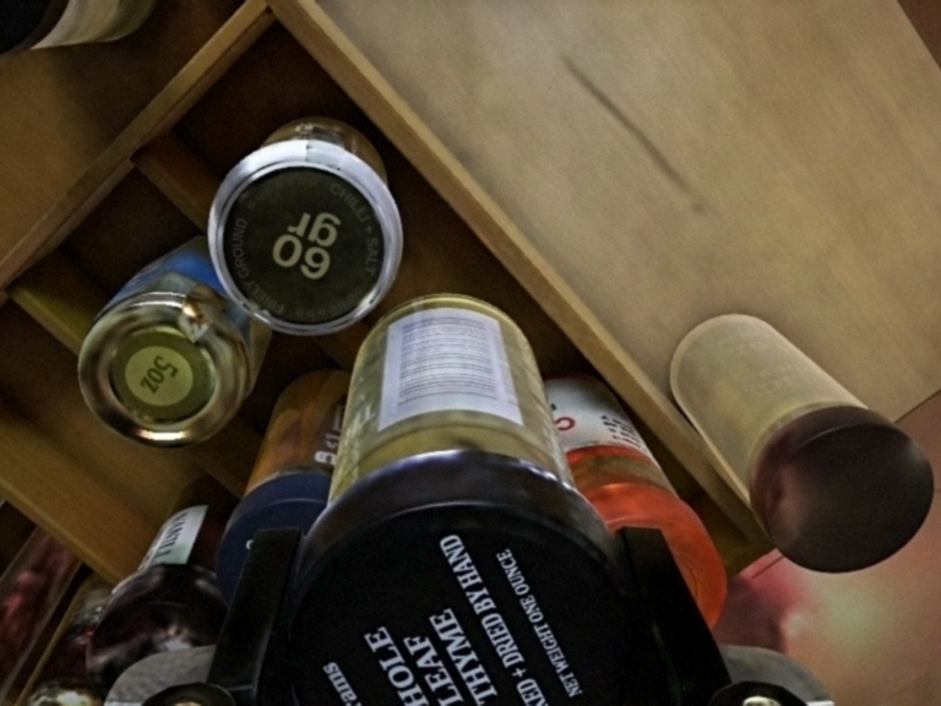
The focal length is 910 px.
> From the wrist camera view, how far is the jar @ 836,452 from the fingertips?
roughly 163 millimeters
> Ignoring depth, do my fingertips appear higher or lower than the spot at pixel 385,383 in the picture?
lower
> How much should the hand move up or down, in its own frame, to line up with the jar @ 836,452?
down: 34 millimeters
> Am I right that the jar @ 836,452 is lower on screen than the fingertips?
no
